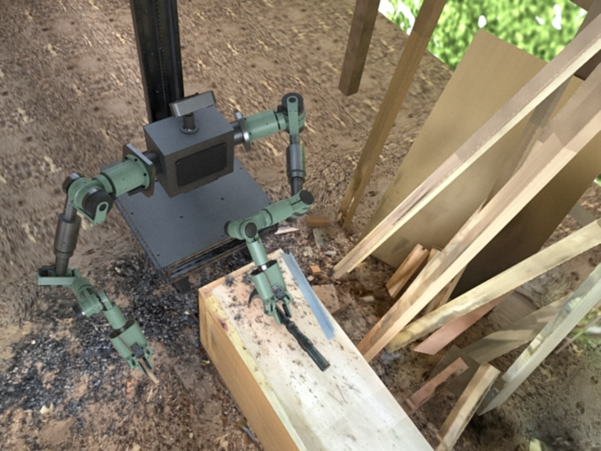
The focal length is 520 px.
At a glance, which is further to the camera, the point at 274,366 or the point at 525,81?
the point at 525,81

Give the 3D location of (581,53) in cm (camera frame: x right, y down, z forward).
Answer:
(87.5, -53.7, 162.5)

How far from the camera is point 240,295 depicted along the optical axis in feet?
6.048

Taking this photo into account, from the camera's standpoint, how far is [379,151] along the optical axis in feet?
7.443

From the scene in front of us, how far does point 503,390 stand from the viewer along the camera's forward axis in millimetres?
1960

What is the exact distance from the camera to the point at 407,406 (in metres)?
2.008

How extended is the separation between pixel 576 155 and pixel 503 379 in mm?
909

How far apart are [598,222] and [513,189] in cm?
33.3

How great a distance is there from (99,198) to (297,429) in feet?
3.079

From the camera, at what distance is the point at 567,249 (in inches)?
65.44

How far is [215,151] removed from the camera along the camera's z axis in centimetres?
188.4

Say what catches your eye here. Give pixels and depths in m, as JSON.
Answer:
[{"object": "big light-brown beam", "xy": [489, 219], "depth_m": 1.542}, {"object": "short brown plank", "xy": [408, 272], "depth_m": 2.359}, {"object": "wooden beam", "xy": [347, 206], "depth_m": 2.501}, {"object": "blue-grey angle strip", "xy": [303, 286], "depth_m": 1.896}, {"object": "long thin batten", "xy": [567, 51], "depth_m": 1.645}, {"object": "long yellowish batten", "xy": [480, 296], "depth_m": 1.891}]

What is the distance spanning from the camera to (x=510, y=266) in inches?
89.25

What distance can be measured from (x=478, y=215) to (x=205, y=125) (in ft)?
3.203

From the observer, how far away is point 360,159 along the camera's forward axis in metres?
2.340

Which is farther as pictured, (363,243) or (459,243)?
(363,243)

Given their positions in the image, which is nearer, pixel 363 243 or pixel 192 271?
pixel 192 271

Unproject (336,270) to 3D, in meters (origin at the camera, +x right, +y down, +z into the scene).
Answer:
(0.166, 0.206, 2.397)
